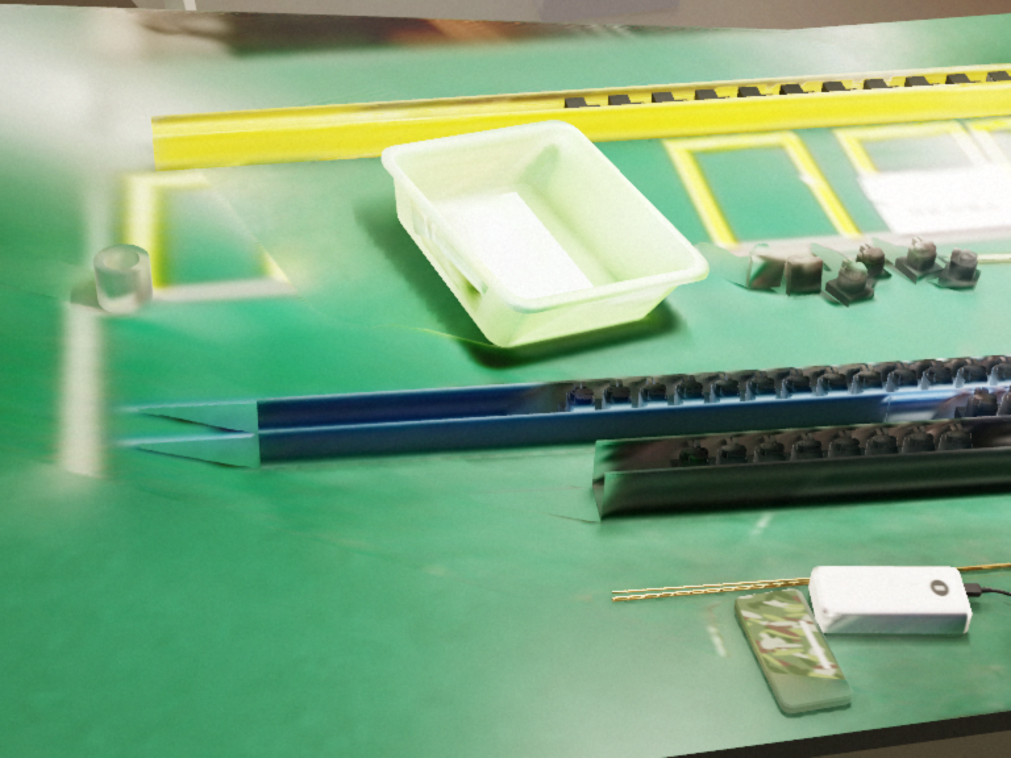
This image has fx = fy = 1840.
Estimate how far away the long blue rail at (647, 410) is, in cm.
208.1
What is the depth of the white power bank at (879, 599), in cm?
186.3
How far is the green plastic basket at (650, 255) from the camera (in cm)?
243.0
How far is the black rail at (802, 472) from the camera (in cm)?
199.7
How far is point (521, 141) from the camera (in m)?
2.442
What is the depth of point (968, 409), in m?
2.096
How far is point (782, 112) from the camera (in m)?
2.633
